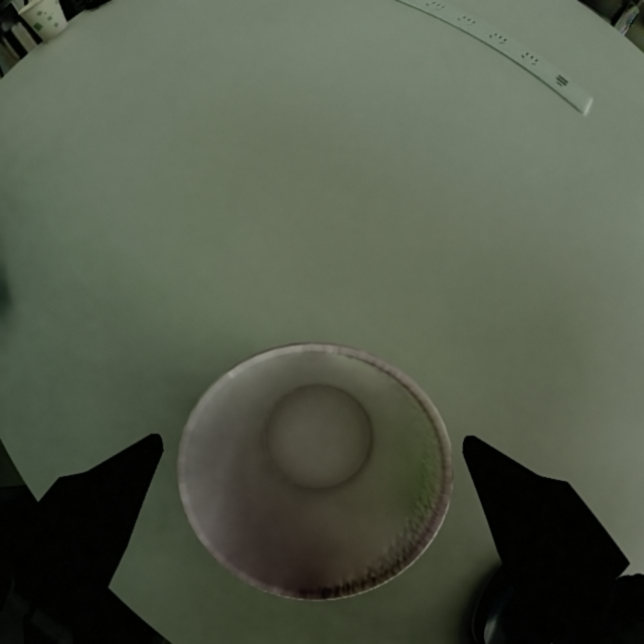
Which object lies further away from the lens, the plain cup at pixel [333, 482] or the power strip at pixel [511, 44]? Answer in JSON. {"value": "power strip"}
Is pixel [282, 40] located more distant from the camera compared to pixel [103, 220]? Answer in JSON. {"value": true}
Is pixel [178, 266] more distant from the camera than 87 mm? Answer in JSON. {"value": true}
